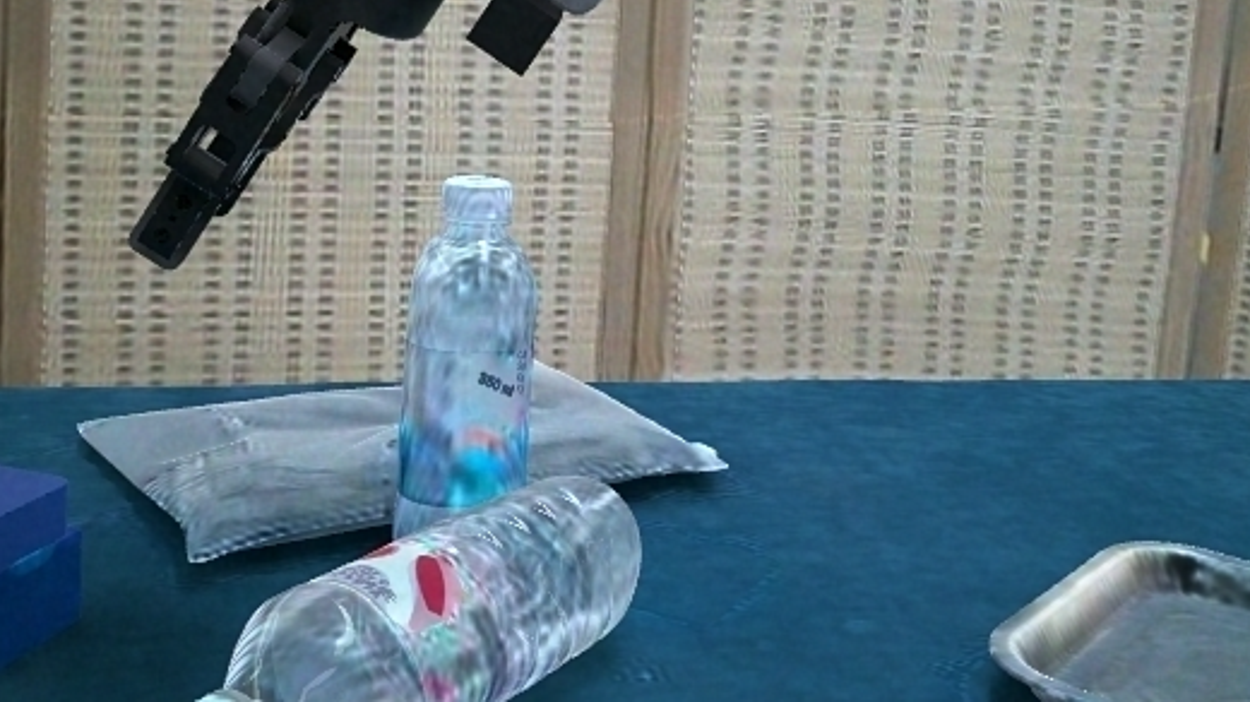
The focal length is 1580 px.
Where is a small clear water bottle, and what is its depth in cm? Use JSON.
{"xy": [443, 462], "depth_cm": 66.9}
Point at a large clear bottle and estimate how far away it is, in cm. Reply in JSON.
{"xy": [537, 582], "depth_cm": 56.6}
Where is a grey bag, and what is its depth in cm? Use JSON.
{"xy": [251, 494], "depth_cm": 69.7}
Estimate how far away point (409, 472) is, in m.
0.676
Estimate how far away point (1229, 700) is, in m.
0.623
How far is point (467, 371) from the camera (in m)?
0.663
